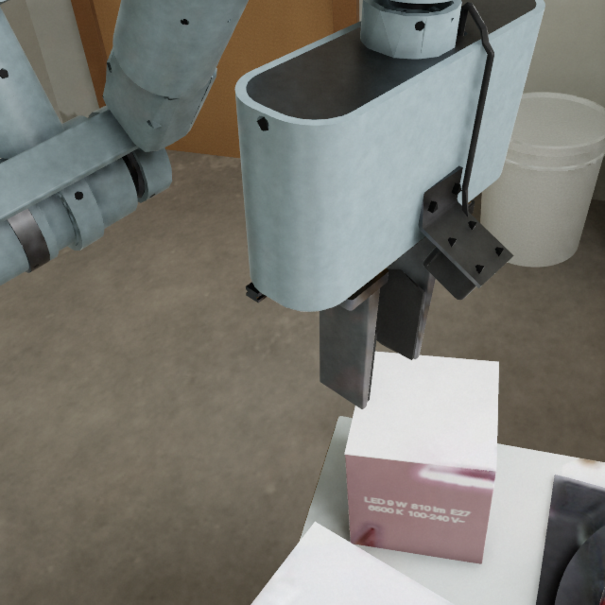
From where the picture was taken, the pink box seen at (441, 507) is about 42.3cm away.
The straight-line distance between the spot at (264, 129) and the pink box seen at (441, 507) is 27.5cm.
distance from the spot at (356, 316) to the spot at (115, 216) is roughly 20.0cm
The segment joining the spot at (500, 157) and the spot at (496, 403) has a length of 15.8cm.
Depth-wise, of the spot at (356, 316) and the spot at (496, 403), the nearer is the spot at (356, 316).
